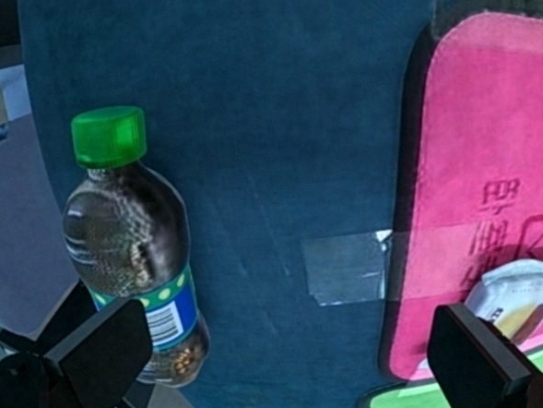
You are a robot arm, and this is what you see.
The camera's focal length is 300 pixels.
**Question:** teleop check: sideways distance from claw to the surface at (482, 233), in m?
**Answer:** Right by 0.11 m.

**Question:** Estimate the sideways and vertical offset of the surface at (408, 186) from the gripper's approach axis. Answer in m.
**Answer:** Right by 0.05 m; up by 0.04 m.

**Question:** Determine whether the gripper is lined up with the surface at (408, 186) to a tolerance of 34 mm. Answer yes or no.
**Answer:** No.

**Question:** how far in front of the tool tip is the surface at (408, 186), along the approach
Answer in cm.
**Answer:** 6 cm.

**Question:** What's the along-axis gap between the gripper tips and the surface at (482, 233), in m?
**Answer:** 0.07 m.

